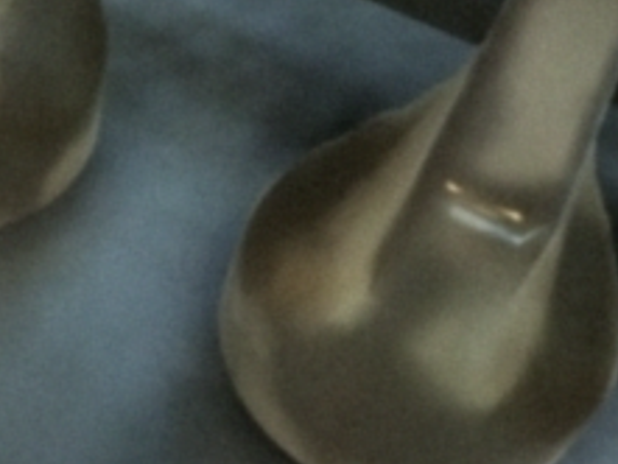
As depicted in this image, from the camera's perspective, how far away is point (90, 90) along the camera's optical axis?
15.4 cm

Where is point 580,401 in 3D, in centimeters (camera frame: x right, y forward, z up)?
(2.7, 14.0, -1.7)

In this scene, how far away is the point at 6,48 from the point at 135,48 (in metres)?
0.039

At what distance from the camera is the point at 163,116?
0.175m

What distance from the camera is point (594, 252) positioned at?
0.482ft

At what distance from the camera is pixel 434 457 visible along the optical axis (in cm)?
13.5

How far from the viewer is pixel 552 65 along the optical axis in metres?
0.124

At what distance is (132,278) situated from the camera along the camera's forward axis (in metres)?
0.158

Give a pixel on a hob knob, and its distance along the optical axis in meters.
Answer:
(409,289), 0.120 meters

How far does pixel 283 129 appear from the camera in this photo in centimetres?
17.9

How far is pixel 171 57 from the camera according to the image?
0.183m

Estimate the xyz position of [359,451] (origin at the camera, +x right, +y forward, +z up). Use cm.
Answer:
(0.5, 13.7, -2.3)
